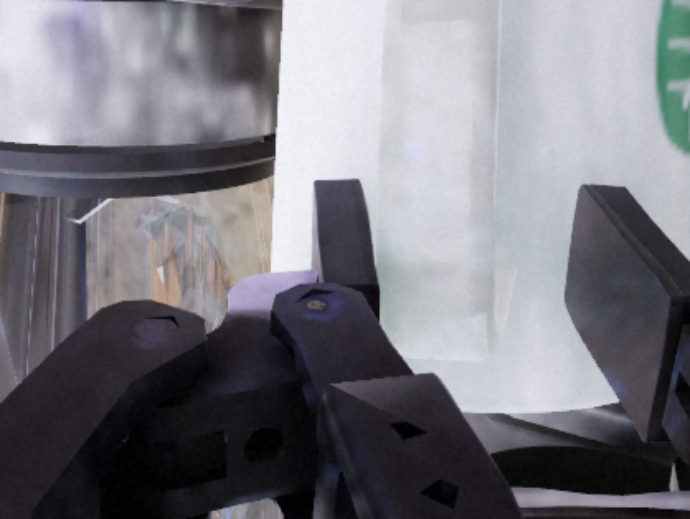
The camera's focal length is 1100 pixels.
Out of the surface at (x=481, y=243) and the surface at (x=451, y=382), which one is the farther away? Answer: The surface at (x=451, y=382).
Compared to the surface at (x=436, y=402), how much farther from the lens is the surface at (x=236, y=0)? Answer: 22.6 cm farther.
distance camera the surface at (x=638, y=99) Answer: Roughly 18.8 cm from the viewpoint.
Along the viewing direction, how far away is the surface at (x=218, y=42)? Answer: The depth is 33.9 cm.
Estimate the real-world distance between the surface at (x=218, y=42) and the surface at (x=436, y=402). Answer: ~25.5 cm
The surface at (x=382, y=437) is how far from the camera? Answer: Roughly 9.7 cm from the viewpoint.
